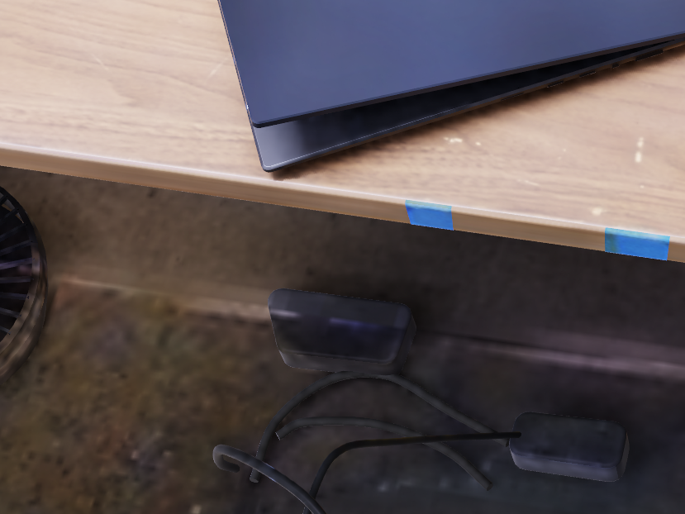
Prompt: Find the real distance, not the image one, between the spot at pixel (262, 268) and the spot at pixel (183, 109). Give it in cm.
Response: approx. 98 cm

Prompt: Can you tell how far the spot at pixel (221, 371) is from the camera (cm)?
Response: approx. 207 cm

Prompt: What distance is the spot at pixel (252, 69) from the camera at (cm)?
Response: approx. 108 cm

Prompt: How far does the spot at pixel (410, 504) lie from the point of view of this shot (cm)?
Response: approx. 197 cm

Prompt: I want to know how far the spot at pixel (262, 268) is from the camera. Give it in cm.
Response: approx. 211 cm

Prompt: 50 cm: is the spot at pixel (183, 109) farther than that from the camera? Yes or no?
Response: yes

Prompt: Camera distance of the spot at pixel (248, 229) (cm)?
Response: approx. 214 cm

